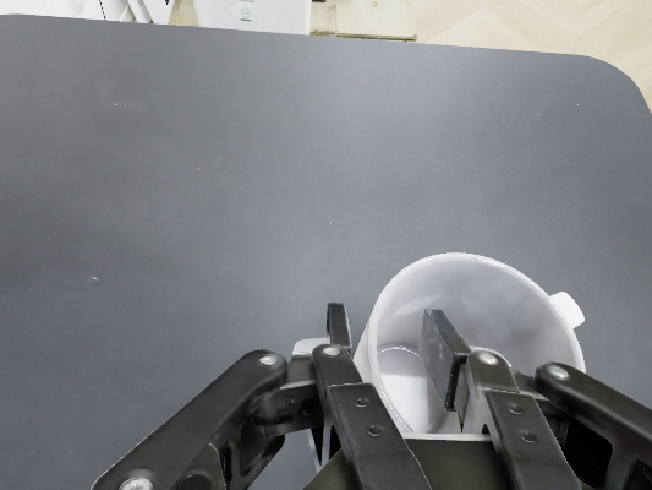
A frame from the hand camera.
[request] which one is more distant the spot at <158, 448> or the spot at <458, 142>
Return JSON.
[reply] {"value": "spot at <458, 142>"}
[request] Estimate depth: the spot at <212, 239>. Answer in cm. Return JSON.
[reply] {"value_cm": 31.1}
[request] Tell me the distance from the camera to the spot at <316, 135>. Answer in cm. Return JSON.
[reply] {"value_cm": 36.6}
